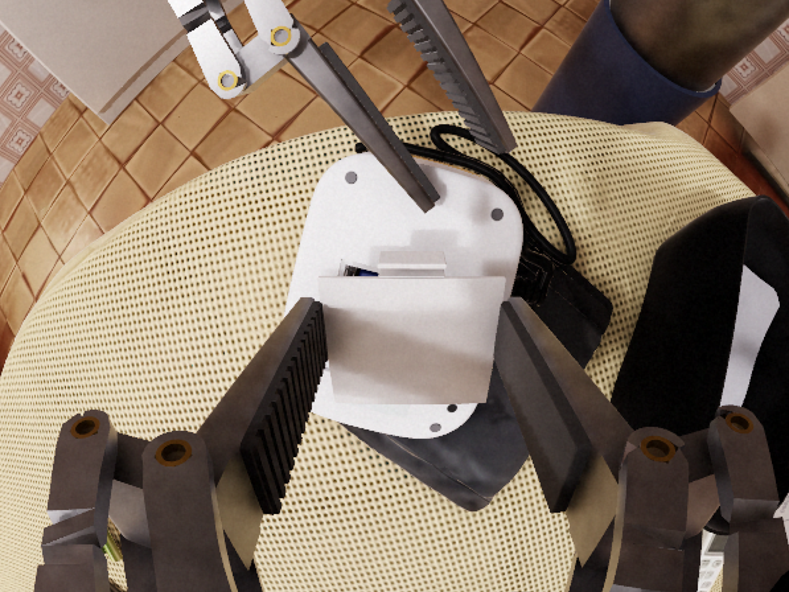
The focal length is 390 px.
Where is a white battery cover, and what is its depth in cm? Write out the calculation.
Position in the image: (419, 360)
Edge pixels: (325, 327), (496, 327)
Size in pixels = 496 - 325 = 171 px
Real size ≈ 5.3 cm
Depth = focal length · real size / size in pixels = 390 · 5.3 / 171 = 12.1 cm
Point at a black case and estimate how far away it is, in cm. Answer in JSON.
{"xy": [682, 290], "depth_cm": 17.9}
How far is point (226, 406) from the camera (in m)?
0.06
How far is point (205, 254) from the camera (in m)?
0.21
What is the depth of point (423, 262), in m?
0.11
